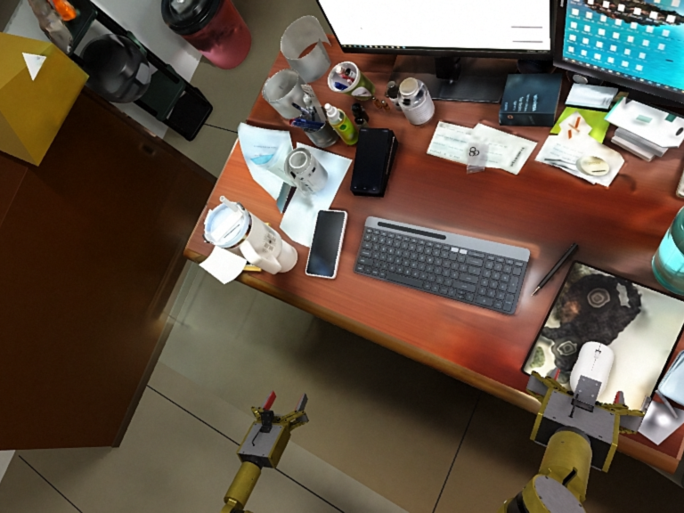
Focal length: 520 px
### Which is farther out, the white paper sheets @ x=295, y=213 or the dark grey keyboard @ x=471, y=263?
I think the white paper sheets.

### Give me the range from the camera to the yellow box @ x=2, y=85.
It's 1.31m away.

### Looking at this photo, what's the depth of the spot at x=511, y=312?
Maybe 1.05m.

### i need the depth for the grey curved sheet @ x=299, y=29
Roughly 1.39m.

